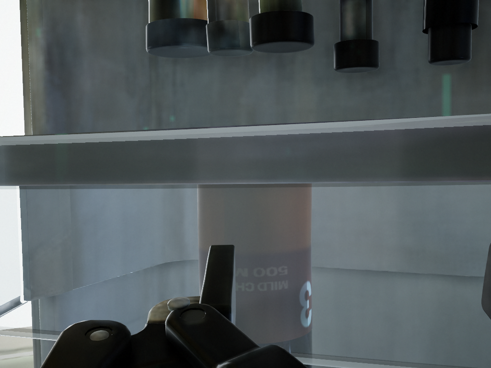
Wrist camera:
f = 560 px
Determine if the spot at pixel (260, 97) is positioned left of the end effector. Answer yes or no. Yes
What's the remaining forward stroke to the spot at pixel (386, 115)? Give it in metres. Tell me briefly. The along-axis distance from the fingertips to the spot at pixel (386, 115) works out to 0.248m.
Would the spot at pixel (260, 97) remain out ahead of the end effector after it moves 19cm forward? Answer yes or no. Yes
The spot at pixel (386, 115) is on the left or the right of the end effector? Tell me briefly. To reach the spot at pixel (386, 115), the hand has to go right.
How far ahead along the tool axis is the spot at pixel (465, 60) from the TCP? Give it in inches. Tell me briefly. Looking down the gripper's axis, the fingertips are behind the spot at pixel (465, 60) by 6.0in.
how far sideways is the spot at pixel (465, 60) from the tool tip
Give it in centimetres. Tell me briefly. Taken left-right from the claw, the spot at pixel (465, 60) is located 8.6cm right.
